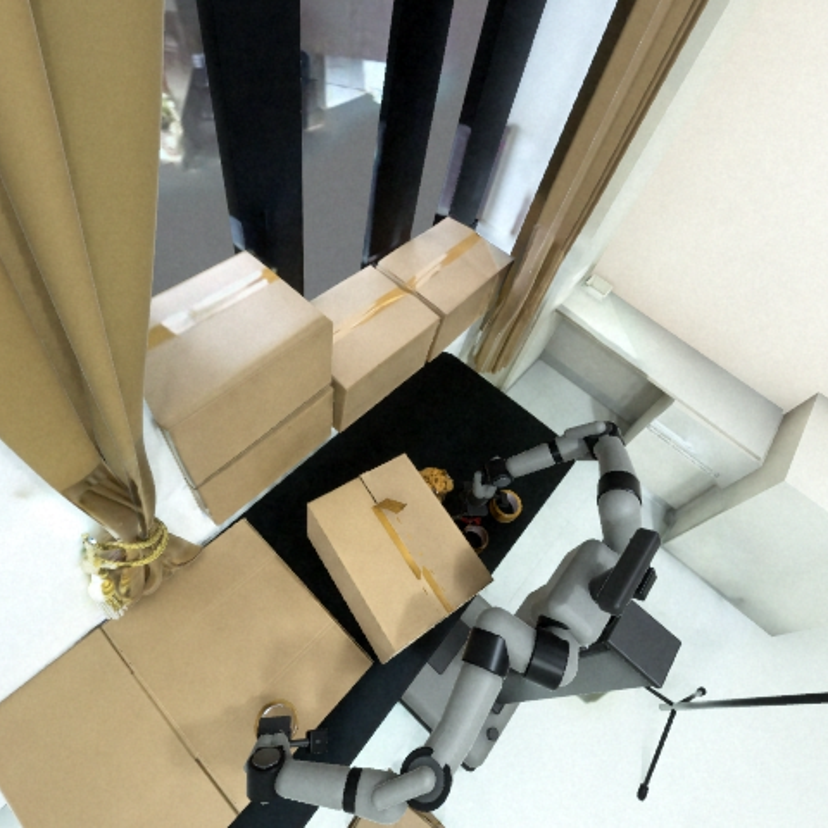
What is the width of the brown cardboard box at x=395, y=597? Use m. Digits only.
0.369
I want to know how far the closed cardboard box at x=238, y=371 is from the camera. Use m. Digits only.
1.002
